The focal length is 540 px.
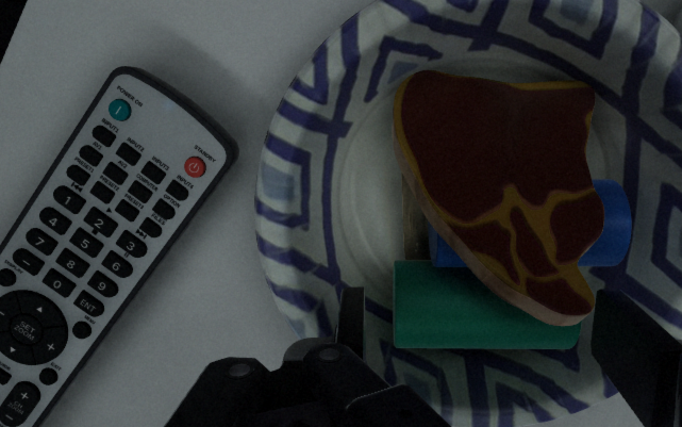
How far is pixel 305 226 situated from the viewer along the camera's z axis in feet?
0.597

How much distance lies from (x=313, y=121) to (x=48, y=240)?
0.349 ft

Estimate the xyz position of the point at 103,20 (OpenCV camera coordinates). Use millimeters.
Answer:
(-85, -69, 196)

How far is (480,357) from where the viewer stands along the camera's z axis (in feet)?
0.649

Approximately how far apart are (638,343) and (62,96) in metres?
0.206

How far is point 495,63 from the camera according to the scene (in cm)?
18.4

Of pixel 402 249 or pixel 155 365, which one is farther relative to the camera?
pixel 155 365

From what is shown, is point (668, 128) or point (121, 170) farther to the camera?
point (121, 170)

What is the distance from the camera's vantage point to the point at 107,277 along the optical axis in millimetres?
198

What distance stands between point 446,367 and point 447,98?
9.5 cm

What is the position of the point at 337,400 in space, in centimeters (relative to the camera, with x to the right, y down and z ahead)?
(-0.1, 3.5, 10.1)

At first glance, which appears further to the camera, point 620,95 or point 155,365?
point 155,365

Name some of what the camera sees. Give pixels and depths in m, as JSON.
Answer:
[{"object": "remote control", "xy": [107, 182], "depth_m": 0.189}]

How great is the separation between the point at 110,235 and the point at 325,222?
76mm

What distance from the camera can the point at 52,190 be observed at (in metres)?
0.191

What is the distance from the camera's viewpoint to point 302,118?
161 millimetres

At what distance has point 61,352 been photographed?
0.207 metres

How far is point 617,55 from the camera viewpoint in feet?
0.523
